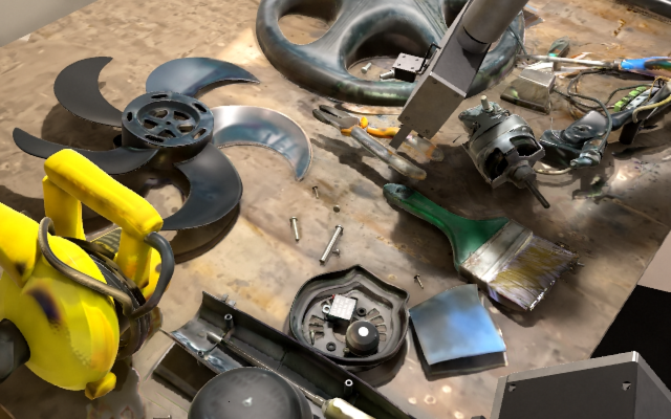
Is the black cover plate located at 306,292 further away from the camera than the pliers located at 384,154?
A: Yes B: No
B
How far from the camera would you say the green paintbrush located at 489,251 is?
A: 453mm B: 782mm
B
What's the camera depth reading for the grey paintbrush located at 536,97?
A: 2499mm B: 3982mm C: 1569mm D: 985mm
D
